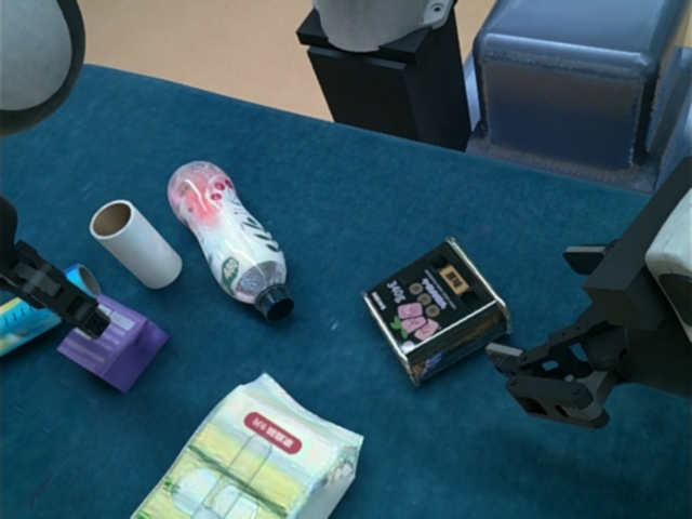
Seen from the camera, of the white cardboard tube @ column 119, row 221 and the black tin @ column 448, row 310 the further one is the white cardboard tube.
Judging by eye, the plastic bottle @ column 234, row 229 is 61.3 cm from the camera.
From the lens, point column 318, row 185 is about 70.2 cm away.
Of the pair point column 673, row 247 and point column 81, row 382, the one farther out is point column 81, row 382.
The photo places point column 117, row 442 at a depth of 60.2 cm.
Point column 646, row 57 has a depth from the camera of 65.6 cm.
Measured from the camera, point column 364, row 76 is 81.0 cm away.
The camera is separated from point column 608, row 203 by 59.8 cm.
